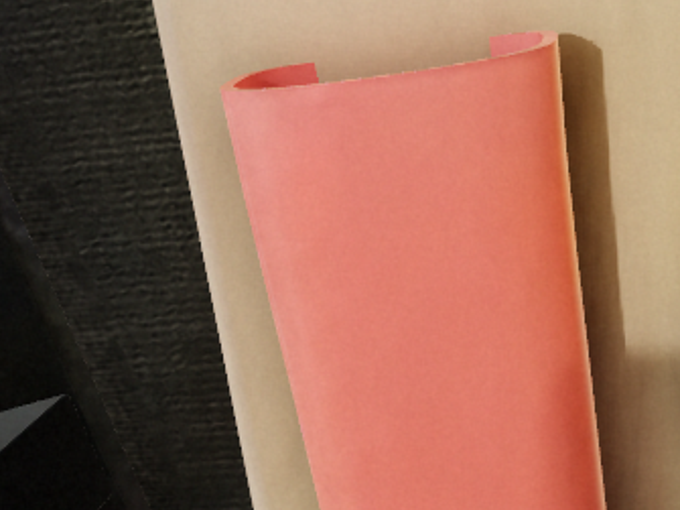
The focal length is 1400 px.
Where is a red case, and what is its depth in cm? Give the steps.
Pixel: (488, 421)
Endpoints: (300, 423), (592, 393)
Span in pixels = sqrt((592 - 300)^2 + (423 - 393)^2) = 294 px
Physical span ≈ 3.8 cm
Distance from the camera = focal length * physical span / span in pixels = 1400 * 3.8 / 294 = 18.1 cm
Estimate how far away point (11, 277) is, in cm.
93.9
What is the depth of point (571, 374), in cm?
17.6
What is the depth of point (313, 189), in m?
0.17
